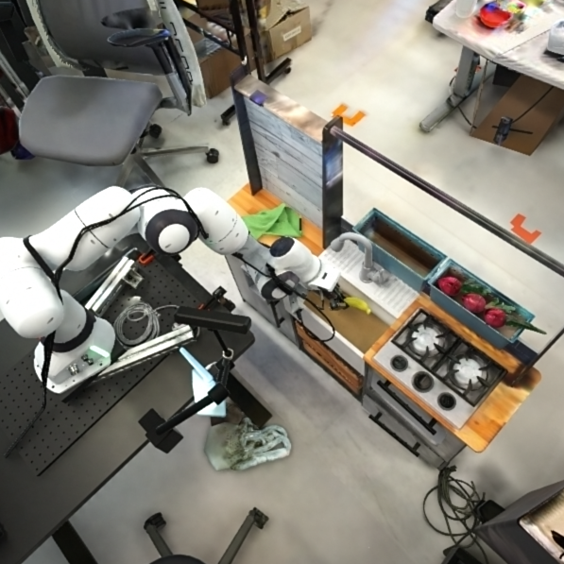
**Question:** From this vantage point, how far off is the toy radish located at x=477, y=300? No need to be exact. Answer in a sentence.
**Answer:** It's 137 cm away.

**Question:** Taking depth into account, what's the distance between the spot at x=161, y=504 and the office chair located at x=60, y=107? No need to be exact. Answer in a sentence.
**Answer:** My estimate is 181 cm.

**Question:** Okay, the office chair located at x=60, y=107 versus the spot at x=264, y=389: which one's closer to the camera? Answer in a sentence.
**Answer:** It's the spot at x=264, y=389.

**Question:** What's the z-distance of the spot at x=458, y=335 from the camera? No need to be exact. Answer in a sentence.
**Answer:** The depth is 147 cm.

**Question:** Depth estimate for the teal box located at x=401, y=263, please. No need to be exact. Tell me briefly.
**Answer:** Roughly 144 cm from the viewpoint.

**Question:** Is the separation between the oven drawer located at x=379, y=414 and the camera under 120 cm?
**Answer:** No

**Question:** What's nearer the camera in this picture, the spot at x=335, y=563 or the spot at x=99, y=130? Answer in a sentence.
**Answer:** Pretty sure it's the spot at x=335, y=563.

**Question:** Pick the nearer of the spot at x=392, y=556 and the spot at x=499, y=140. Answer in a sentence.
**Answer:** I'd say the spot at x=392, y=556.

